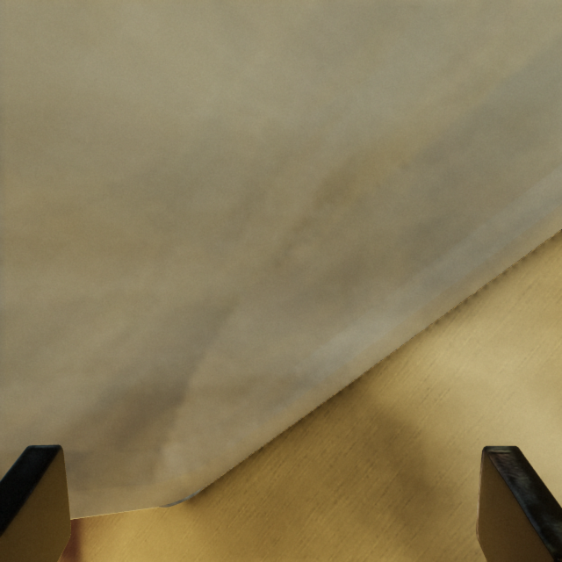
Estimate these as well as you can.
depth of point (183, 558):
292 mm
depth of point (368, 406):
266 mm
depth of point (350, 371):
256 mm
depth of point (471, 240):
219 mm
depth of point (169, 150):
125 mm
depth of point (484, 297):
253 mm
